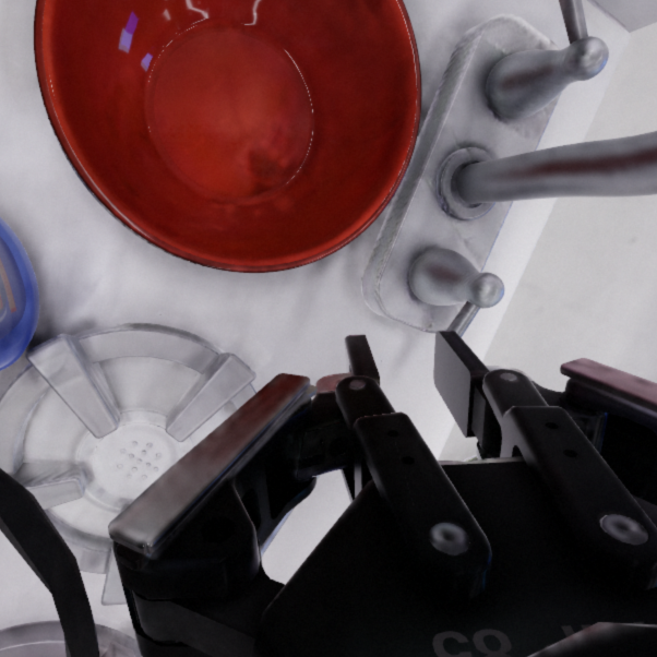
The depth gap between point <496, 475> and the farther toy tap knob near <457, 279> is 12 cm.
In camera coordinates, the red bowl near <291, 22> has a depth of 23 cm.
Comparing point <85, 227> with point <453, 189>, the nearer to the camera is point <85, 227>.
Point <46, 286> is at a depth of 20 cm.
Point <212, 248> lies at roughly 20 cm from the camera.
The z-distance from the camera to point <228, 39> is 23 cm.
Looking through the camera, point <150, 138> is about 22 cm away.
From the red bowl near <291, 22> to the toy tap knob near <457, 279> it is 15 cm.
